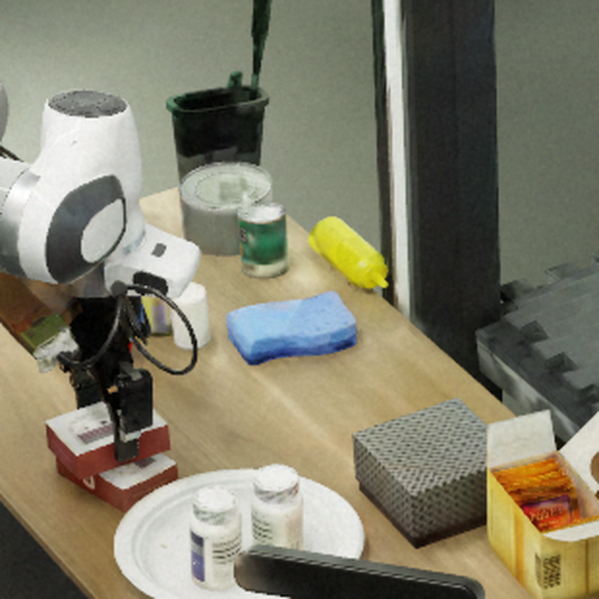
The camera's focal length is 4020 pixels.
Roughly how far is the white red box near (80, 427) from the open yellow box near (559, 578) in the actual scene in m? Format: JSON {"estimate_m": 0.5}
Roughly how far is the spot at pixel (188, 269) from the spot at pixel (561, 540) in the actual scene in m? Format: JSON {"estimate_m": 0.4}
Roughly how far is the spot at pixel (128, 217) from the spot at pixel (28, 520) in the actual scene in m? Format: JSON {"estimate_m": 0.3}
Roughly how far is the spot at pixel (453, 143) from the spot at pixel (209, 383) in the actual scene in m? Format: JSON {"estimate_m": 0.3}
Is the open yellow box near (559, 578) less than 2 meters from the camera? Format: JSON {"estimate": false}
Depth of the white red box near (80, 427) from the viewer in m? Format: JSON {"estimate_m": 3.6}
